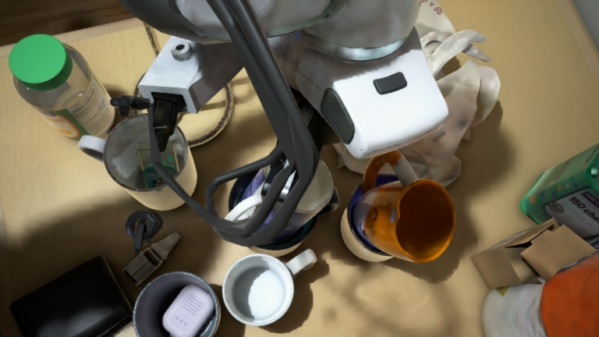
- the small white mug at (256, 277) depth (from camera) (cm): 63
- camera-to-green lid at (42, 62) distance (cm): 53
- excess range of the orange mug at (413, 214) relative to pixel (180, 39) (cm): 26
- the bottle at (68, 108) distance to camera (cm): 57
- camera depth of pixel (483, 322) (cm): 63
